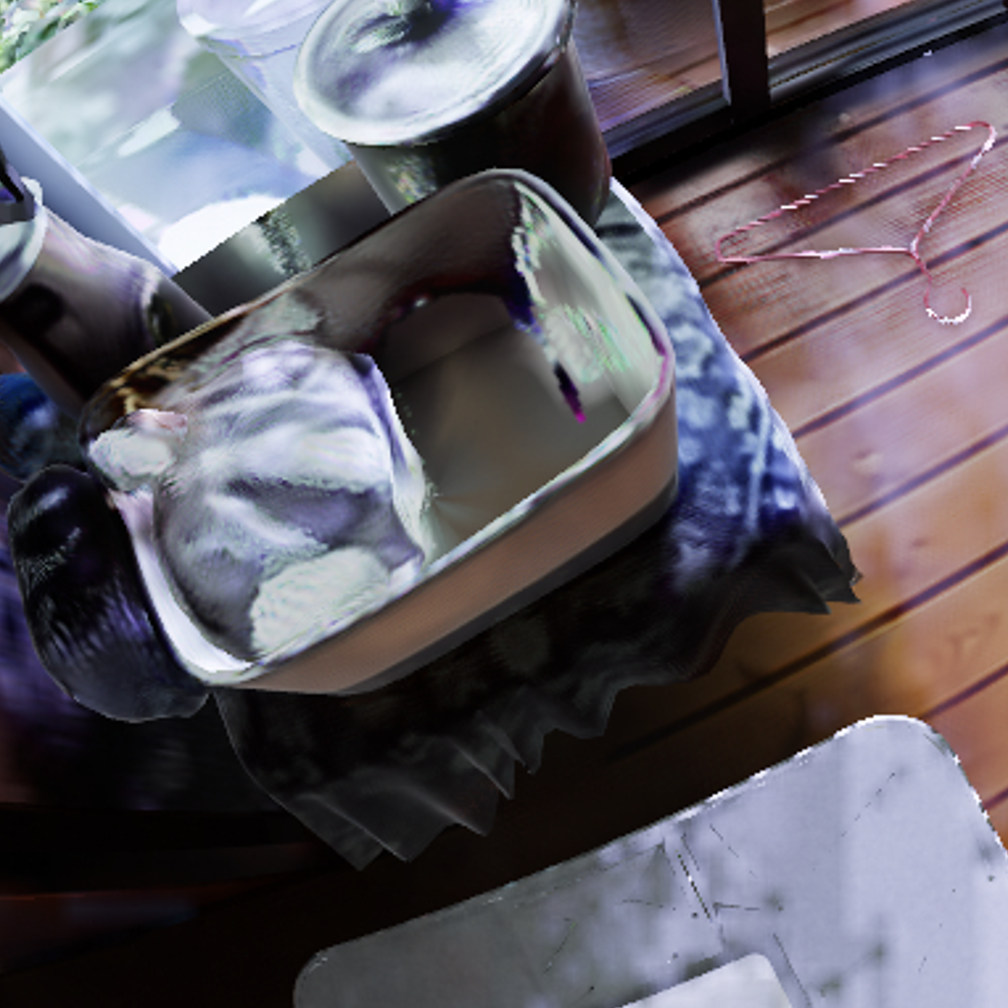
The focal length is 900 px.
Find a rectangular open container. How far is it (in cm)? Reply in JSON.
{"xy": [500, 344], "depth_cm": 62.5}
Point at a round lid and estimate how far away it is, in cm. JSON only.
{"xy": [460, 32], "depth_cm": 50.0}
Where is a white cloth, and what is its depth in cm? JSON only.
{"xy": [249, 544], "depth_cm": 45.4}
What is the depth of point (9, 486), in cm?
57.1
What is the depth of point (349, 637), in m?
0.42
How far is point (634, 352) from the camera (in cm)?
48.9
